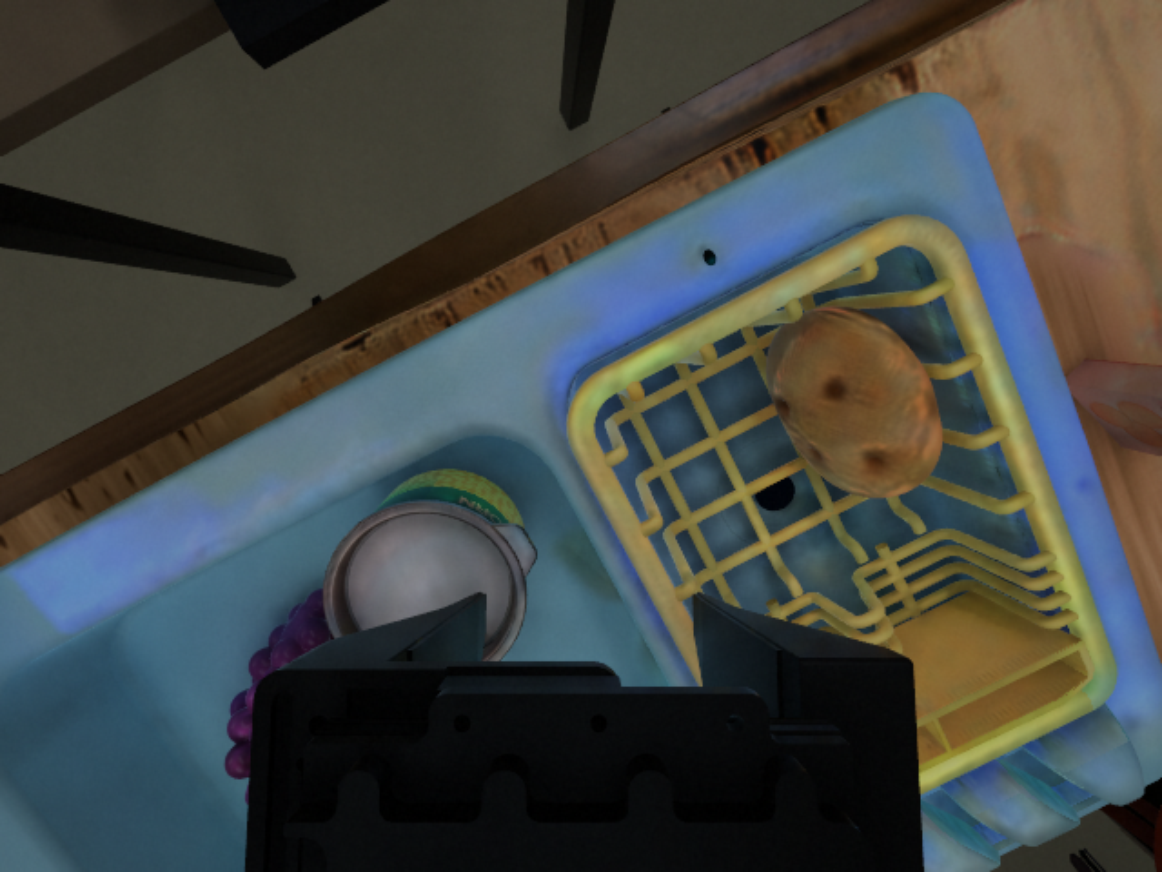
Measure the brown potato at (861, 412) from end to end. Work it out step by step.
Actual size ≈ 6.9 cm
Edge pixels: (811, 310), (902, 493)
Size in pixels = √((902 - 811)² + (493 - 310)²) = 204 px
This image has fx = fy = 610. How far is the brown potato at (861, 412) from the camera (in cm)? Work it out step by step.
Depth = focal length × actual size / size in pixels = 610 × 6.9 / 204 = 20.6 cm
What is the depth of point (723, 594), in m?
0.250
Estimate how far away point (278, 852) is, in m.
0.101
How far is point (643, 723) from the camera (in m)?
0.090
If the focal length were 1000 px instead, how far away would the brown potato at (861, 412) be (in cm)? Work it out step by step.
Depth = focal length × actual size / size in pixels = 1000 × 6.9 / 204 = 33.8 cm
